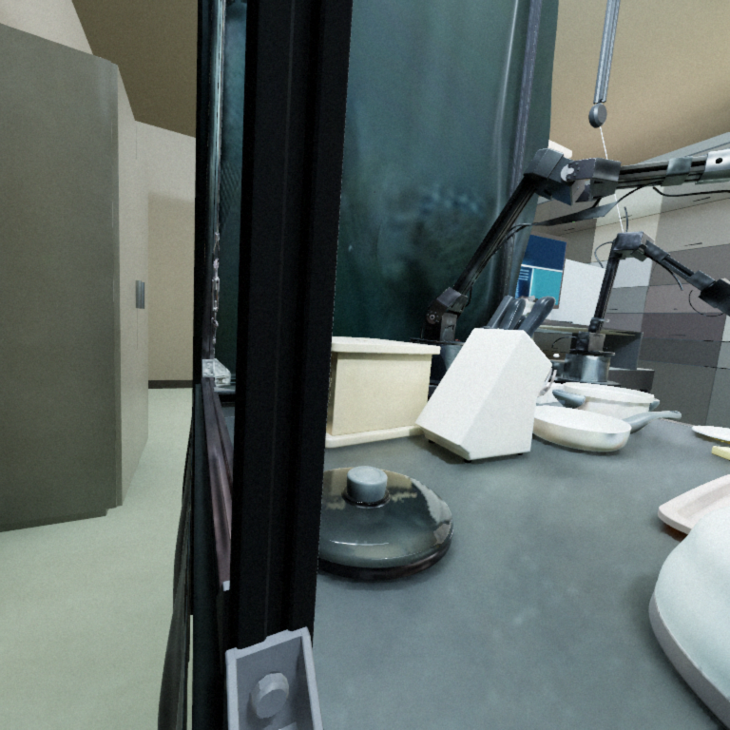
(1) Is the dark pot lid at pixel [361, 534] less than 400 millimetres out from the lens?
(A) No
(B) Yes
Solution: B
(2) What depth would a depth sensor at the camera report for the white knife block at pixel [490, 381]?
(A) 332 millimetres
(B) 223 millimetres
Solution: A
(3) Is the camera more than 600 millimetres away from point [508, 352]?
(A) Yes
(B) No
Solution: B
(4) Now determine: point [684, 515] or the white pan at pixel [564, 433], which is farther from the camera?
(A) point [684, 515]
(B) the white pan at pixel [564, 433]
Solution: B
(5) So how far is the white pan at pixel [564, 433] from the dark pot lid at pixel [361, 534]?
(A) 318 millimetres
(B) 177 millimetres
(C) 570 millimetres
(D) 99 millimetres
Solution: A
